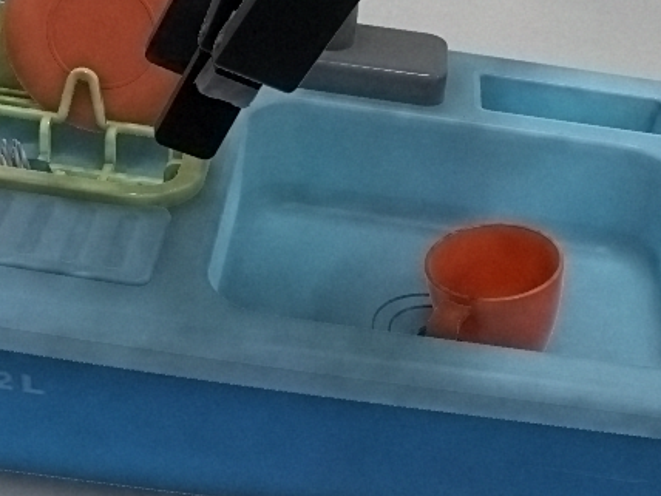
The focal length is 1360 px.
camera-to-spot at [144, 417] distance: 511 mm.
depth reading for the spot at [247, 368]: 471 mm.
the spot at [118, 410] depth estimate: 509 mm.
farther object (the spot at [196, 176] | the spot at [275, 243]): The spot at [275, 243].
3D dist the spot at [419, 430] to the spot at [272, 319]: 71 mm.
